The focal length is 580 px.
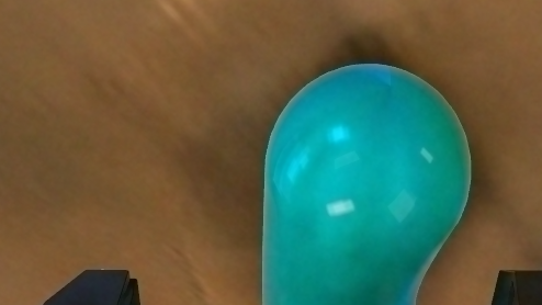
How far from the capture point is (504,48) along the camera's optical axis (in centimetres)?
7.1

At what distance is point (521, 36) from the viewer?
0.228ft

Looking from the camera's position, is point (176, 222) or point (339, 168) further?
point (176, 222)

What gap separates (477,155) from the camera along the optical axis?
0.085 m

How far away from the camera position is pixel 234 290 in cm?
12.1

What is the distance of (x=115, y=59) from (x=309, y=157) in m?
0.035

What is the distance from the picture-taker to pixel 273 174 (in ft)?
0.218

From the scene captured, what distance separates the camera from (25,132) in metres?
0.094

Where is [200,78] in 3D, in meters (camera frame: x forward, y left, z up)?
(0.081, 0.010, 0.011)

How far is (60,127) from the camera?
9.2 cm

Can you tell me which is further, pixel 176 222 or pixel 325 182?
pixel 176 222

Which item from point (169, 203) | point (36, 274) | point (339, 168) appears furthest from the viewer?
point (36, 274)

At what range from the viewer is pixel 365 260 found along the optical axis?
6.4 centimetres

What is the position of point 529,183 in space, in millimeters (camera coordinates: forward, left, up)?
(88, -39, -5)

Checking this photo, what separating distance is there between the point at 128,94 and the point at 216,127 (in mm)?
14

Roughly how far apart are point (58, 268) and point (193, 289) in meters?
0.029

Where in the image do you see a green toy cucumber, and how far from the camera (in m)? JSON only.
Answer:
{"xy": [342, 279], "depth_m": 0.068}
